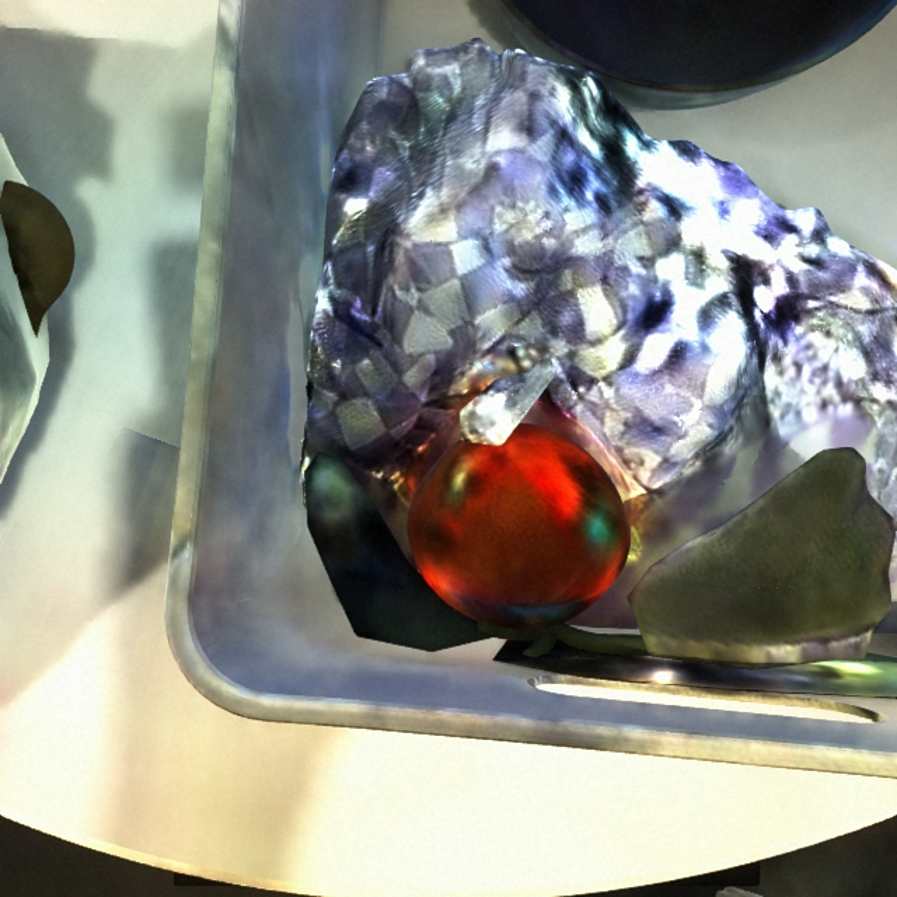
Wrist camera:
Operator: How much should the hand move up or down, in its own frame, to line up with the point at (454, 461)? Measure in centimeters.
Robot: down 1.0 cm
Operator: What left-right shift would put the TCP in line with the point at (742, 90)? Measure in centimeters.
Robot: right 10.1 cm
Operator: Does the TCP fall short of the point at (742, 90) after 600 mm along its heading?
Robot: no
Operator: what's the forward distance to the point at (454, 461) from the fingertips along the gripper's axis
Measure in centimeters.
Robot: 17.8 cm
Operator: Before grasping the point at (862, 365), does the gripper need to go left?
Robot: no
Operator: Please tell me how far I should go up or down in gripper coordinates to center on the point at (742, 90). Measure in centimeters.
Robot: up 9.1 cm
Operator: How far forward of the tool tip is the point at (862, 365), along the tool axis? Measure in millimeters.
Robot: 230 mm
